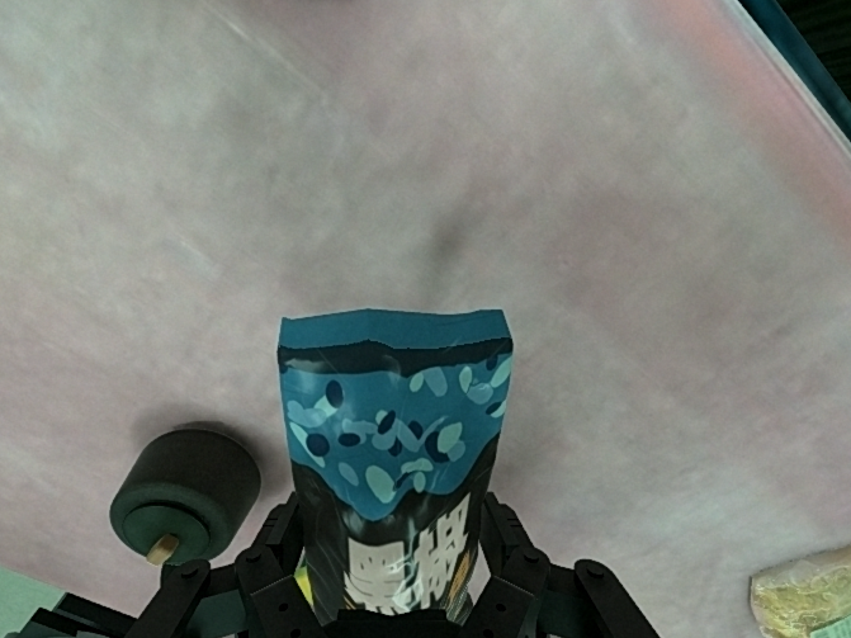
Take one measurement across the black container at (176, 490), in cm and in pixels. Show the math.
Physical span ≈ 8.9 cm
Edges: (133, 464), (239, 528)
Span in pixels = √((239 − 133)² + (528 − 464)²) = 124 px
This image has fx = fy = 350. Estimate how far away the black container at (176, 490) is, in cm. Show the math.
Depth = focal length × physical span ÷ span in pixels = 350 × 8.9 ÷ 124 = 25.1 cm
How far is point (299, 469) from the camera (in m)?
0.137
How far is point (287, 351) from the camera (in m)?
0.126
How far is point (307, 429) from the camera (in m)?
0.130
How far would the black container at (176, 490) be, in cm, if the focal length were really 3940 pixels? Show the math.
Depth = focal length × physical span ÷ span in pixels = 3940 × 8.9 ÷ 124 = 282.8 cm
